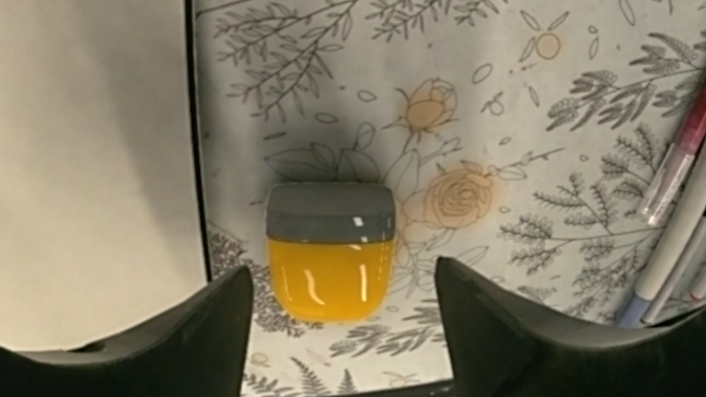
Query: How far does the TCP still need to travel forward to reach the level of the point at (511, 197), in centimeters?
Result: Still 3.1 cm.
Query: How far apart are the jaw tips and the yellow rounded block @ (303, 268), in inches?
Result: My estimate: 0.8 in.
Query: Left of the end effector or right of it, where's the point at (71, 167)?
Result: Left, that's it.
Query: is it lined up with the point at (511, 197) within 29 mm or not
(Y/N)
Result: N
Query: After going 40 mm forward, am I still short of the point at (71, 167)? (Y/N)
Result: N
